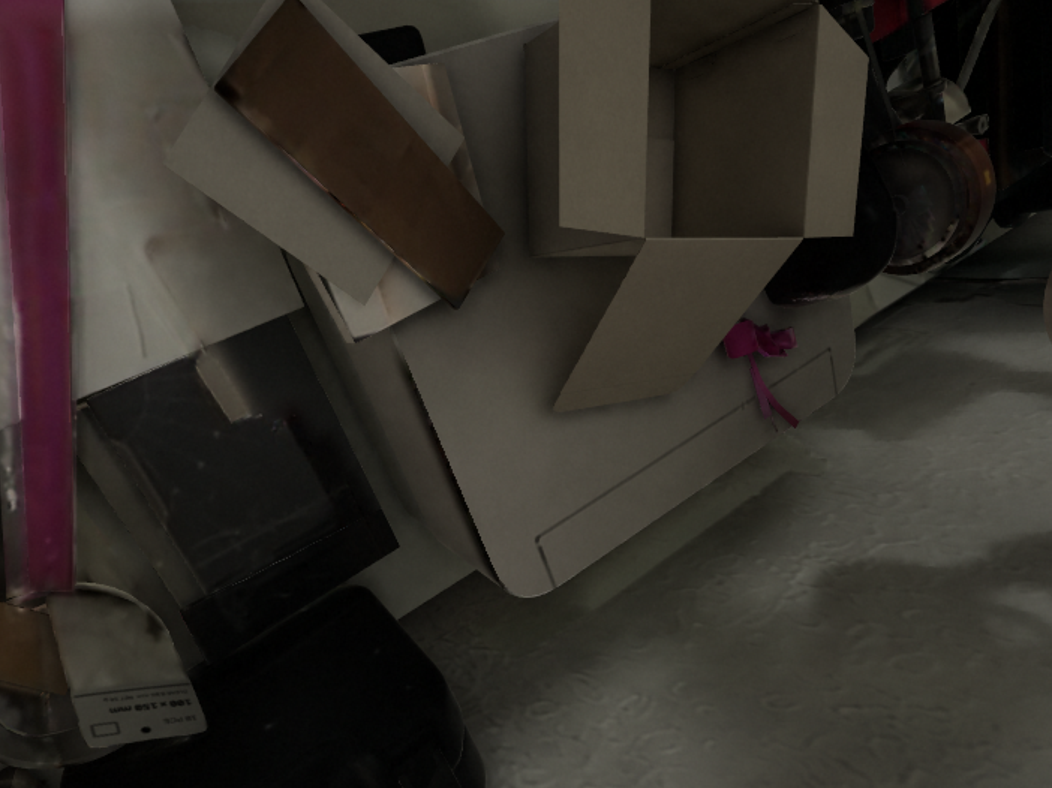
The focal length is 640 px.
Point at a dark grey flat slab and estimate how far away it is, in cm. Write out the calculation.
Location: (215, 484)
Edge pixels: (182, 356), (302, 606)
Size in pixels = sqrt((302 - 182)^2 + (606 - 356)^2) = 277 px
Actual size: about 19.3 cm
Distance = focal length * actual size / size in pixels = 640 * 19.3 / 277 = 44.6 cm
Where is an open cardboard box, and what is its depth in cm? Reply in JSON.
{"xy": [696, 198], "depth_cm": 39.7}
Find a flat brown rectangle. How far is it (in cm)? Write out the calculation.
Location: (322, 129)
Edge pixels: (332, 197), (404, 118)
Size in pixels = sqrt((404 - 332)^2 + (197 - 118)^2) = 107 px
Actual size: about 5.2 cm
Distance = focal length * actual size / size in pixels = 640 * 5.2 / 107 = 31.1 cm
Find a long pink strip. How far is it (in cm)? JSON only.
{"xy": [24, 460], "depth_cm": 36.7}
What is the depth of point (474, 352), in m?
0.369
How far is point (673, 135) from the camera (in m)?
0.404
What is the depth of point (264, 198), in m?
0.285
